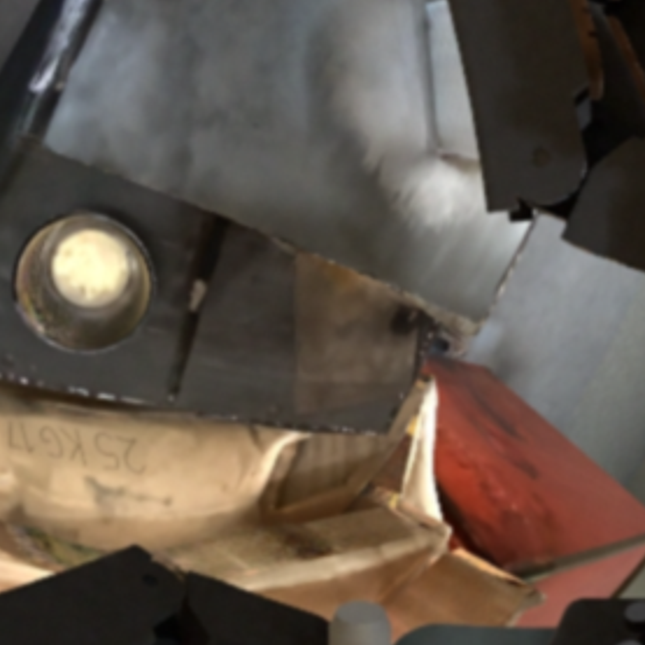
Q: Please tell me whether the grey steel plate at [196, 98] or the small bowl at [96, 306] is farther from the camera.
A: Of the two, the grey steel plate at [196, 98] and the small bowl at [96, 306], the farther is the small bowl.
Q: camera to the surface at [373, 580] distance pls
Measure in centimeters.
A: Measured from the camera, the surface at [373, 580] is 43.7 centimeters away.
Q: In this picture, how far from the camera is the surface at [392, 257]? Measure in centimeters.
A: Looking through the camera, the surface at [392, 257] is about 30.8 centimeters away.
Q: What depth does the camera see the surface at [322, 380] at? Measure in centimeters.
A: Looking through the camera, the surface at [322, 380] is about 45.1 centimeters away.
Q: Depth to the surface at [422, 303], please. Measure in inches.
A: The surface at [422, 303] has a depth from the camera of 13.5 inches.
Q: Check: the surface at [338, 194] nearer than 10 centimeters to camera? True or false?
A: false
